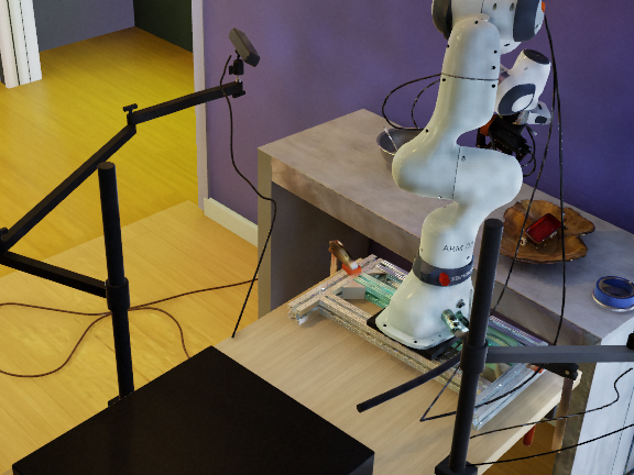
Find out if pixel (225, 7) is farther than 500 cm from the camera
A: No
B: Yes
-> A
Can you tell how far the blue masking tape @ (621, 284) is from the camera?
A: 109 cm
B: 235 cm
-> B
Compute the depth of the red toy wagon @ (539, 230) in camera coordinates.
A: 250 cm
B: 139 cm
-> A
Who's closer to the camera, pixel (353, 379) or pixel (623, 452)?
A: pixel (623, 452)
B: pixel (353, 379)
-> B
